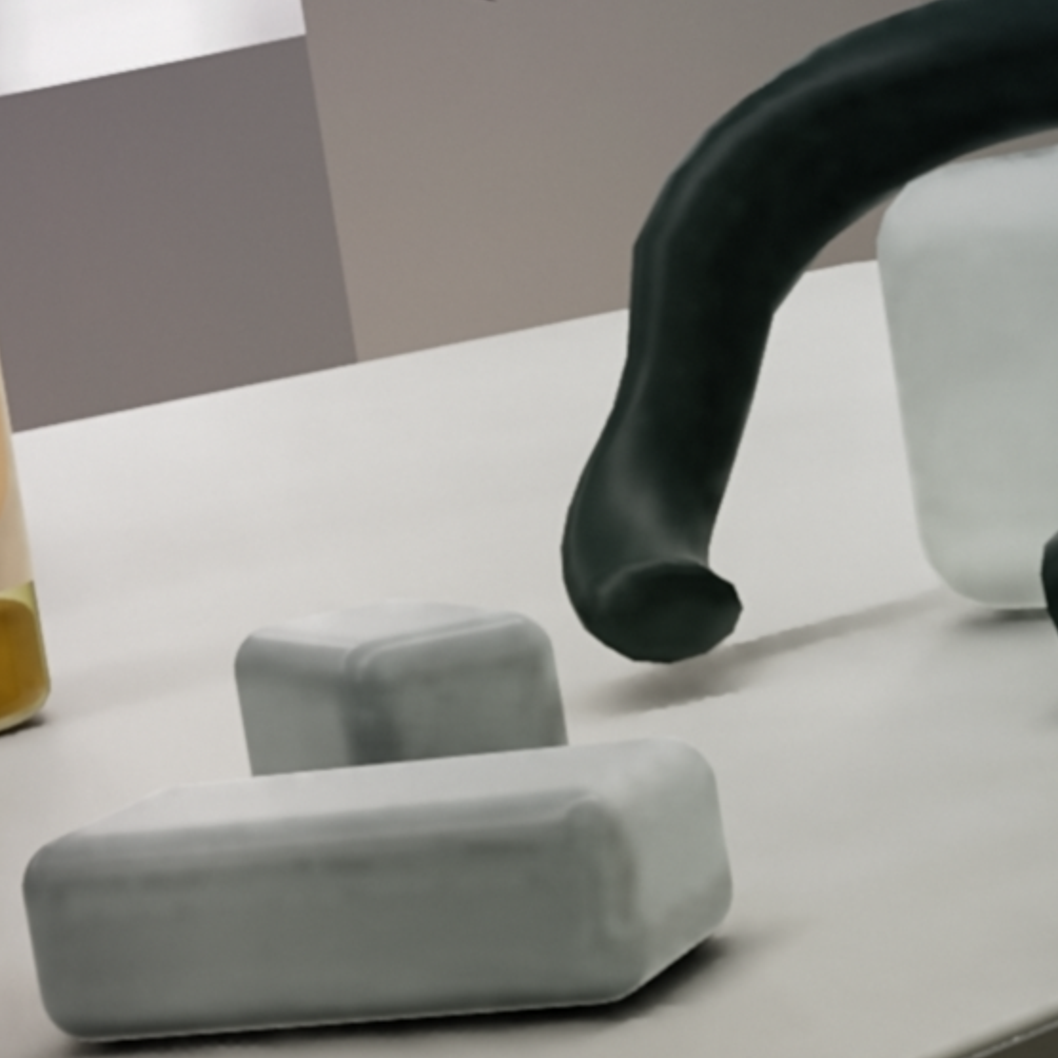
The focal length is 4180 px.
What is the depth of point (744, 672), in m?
0.706
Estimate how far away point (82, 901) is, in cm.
47.2
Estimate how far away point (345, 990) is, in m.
0.462
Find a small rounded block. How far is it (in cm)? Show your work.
Position in the image: (377, 803)
Edge pixels: (64, 833), (717, 784)
Size in pixels = √((717 − 64)² + (833 − 784)²) = 655 px
True size ≈ 7.5 cm
Depth = focal length × true size / size in pixels = 4180 × 7.5 / 655 = 47.9 cm
